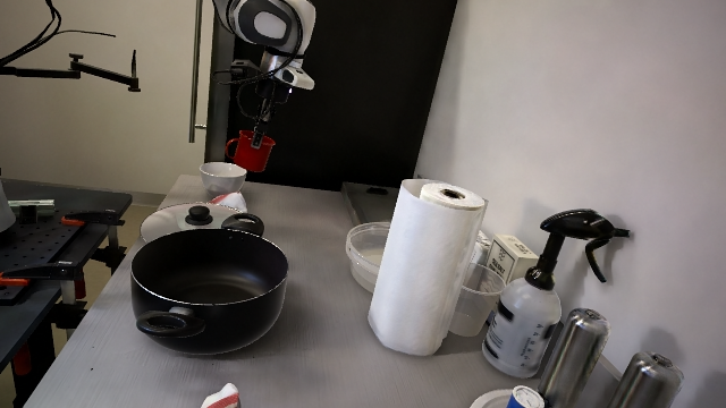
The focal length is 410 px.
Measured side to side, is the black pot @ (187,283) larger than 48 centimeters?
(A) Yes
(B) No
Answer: (B)
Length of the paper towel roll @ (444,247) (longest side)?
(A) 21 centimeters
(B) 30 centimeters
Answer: (B)
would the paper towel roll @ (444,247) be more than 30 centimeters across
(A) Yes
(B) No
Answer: (B)
